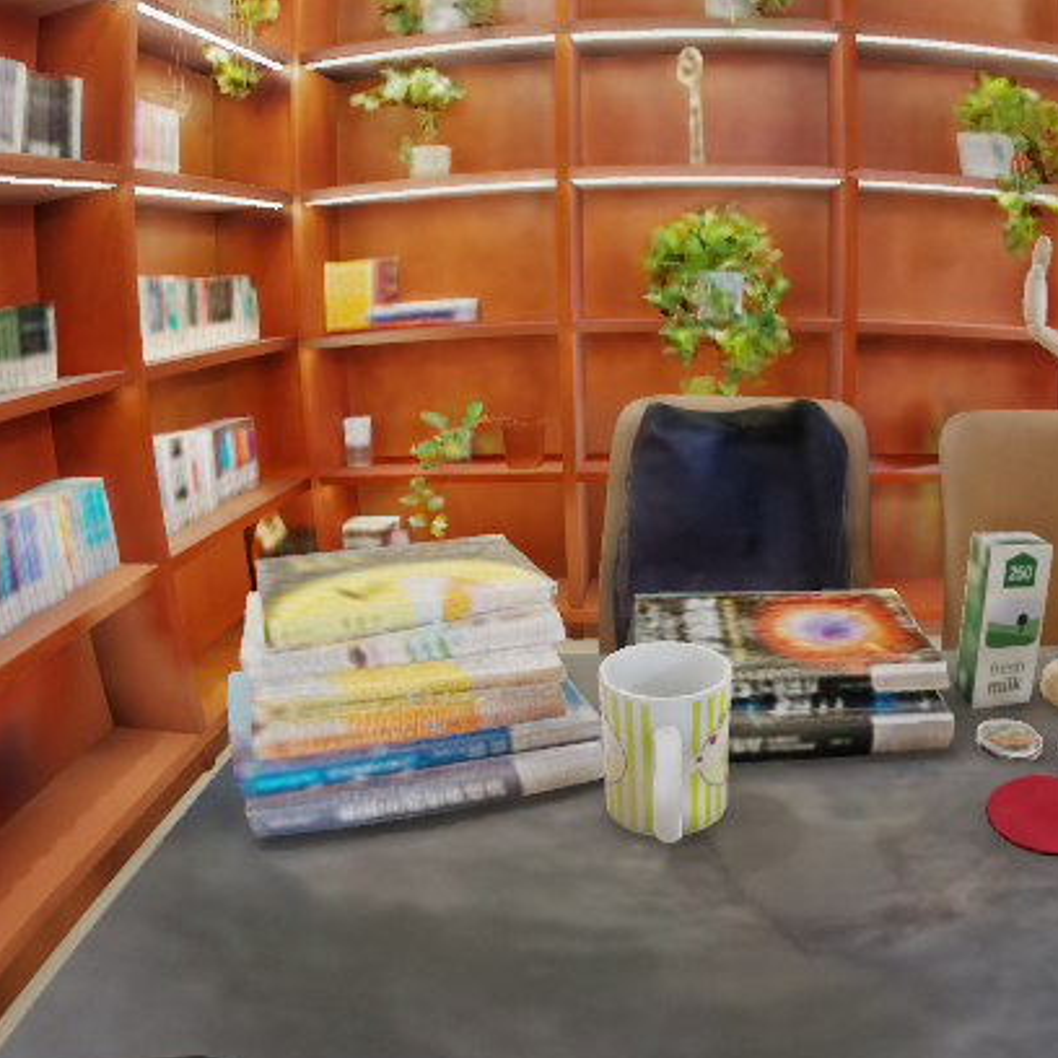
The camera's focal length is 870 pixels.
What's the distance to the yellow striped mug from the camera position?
approx. 476 mm
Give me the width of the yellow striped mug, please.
approx. 72 mm
